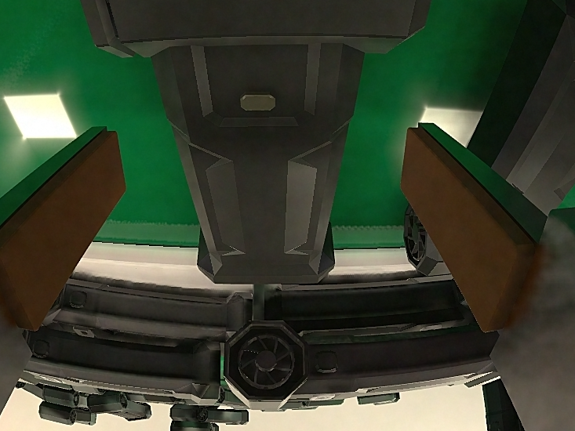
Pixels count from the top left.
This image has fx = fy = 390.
[request] Compute the lateral displacement of the surface at (322, 160) from the center of the fingertips.
[reply] right: 17 millimeters
[request] How far ahead along the tool axis is the surface at (322, 160) from the TCP?
[reply] 23 millimeters
[request] What horizontal-and-vertical displacement aligns the gripper with the surface at (67, 313)?
[reply] left: 119 millimeters, down: 131 millimeters
[request] how far till the fingertips are even with the surface at (67, 313)
[reply] 71 millimeters
[request] wrist camera vertical offset from the tool axis to the surface at (322, 160)
[reply] down: 10 millimeters
